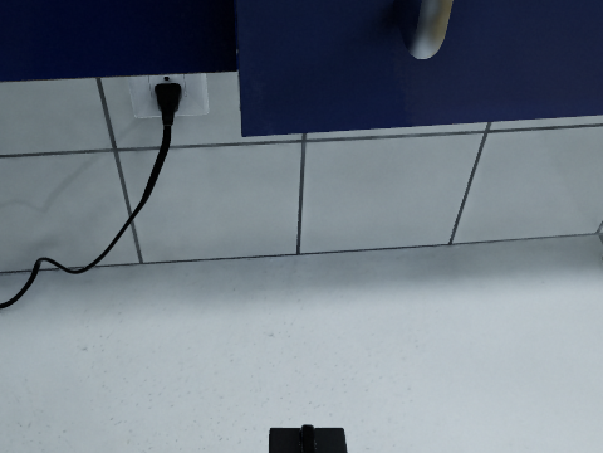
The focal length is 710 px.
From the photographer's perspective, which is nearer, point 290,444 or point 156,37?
point 290,444

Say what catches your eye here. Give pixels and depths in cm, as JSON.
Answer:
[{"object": "black power cord", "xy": [38, 263], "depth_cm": 80.9}]

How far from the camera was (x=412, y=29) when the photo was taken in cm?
20.0

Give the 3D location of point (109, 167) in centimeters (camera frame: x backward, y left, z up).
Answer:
(-77.0, 20.8, 6.4)

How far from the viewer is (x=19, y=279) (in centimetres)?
88.5

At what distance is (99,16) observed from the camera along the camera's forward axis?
238mm

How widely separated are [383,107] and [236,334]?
636 millimetres

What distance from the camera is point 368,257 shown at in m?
0.928

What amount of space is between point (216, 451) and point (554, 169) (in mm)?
506

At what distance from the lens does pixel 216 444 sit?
0.761m

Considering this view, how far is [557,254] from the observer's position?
0.943 metres

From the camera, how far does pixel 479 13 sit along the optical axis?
8.63 inches

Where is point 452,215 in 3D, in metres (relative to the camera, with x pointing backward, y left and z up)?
(-0.897, -0.189, 0.013)

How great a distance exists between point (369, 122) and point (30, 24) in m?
0.119

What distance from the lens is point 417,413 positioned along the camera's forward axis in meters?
0.794

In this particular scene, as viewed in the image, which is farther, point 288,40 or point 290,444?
point 288,40

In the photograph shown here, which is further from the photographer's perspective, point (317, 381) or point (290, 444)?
point (317, 381)

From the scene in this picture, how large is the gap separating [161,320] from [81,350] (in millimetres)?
99
